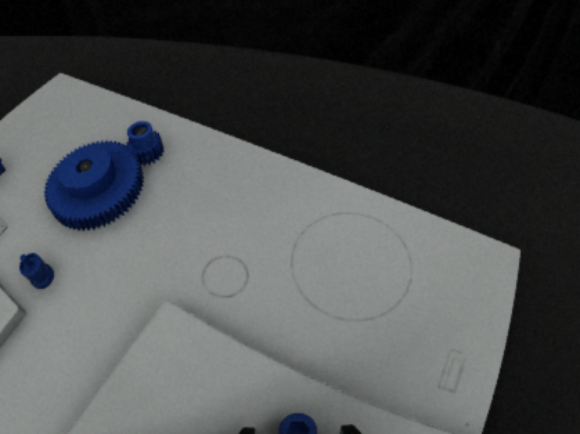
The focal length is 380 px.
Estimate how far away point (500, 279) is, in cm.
17.1
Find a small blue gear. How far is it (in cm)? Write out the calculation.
Location: (154, 147)
Endpoints: (130, 126), (159, 160)
Size in the image = √((159 - 130)² + (160 - 126)²) = 45 px
Physical size ≈ 2.8 cm
Depth = focal length · physical size / size in the image = 380 · 2.8 / 45 = 23.6 cm
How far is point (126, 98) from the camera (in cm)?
27.0
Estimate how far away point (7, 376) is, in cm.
13.3
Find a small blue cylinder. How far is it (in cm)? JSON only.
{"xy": [301, 431], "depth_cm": 11.0}
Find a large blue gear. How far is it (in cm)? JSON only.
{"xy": [111, 198], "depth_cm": 19.5}
